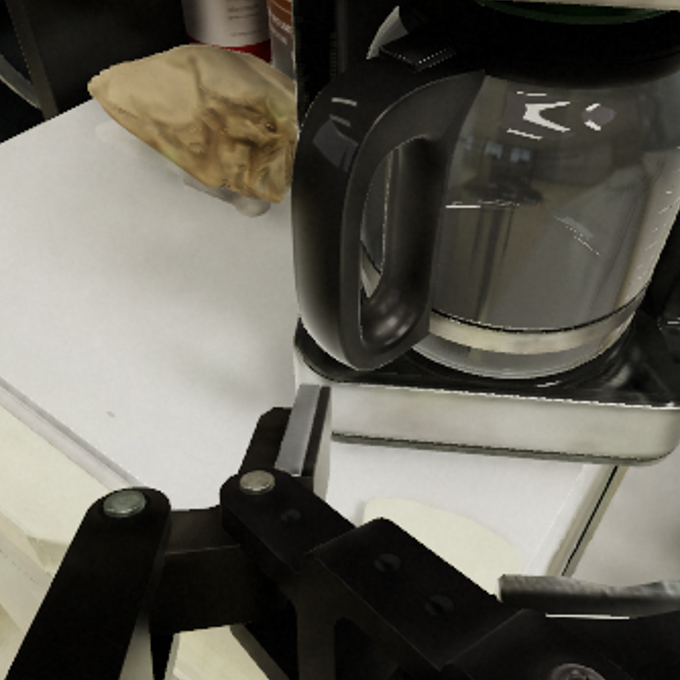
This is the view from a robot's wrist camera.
The distance of the glass coffee pot seen at (518,196) from the point at (263,17) is about 44.8 cm.
Of the point at (263,17) and the glass coffee pot seen at (518,196), the camera is farther from the point at (263,17).
The depth at the point at (469,404) is 33.2 cm.
